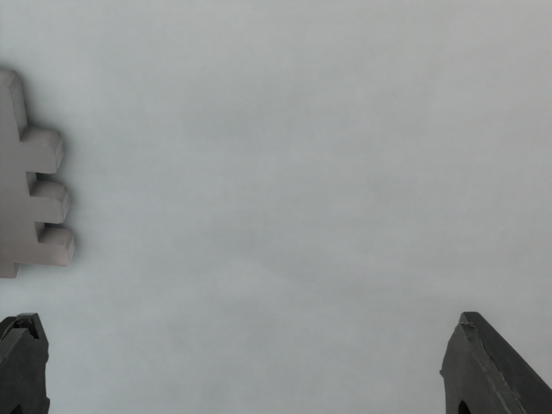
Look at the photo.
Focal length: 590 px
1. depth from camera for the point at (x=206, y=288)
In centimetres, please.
14.6 centimetres.
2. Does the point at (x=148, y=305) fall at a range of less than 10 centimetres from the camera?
No.
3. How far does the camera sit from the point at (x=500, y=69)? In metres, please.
0.105 metres.
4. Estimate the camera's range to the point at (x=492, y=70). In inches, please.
4.1 inches.
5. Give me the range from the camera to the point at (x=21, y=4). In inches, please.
3.8 inches.
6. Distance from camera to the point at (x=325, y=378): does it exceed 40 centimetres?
No.
